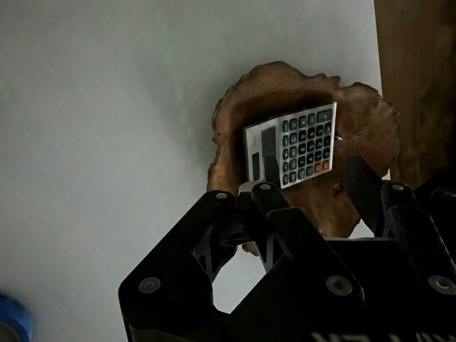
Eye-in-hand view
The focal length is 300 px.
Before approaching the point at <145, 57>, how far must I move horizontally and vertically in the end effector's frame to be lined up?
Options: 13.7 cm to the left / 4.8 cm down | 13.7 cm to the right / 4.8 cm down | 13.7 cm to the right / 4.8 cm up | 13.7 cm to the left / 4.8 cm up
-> 13.7 cm to the left / 4.8 cm up
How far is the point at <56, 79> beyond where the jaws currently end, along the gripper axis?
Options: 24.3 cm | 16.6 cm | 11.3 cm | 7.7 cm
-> 11.3 cm
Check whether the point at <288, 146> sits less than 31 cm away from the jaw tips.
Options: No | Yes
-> Yes
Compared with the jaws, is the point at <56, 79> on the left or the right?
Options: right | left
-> left
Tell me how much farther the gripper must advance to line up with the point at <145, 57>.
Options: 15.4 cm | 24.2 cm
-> 15.4 cm
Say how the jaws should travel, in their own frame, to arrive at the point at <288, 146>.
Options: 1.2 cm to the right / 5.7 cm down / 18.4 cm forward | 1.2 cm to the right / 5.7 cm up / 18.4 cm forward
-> 1.2 cm to the right / 5.7 cm down / 18.4 cm forward
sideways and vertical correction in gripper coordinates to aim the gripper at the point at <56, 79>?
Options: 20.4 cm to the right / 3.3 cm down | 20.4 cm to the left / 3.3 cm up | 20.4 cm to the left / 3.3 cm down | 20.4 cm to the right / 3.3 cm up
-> 20.4 cm to the left / 3.3 cm up
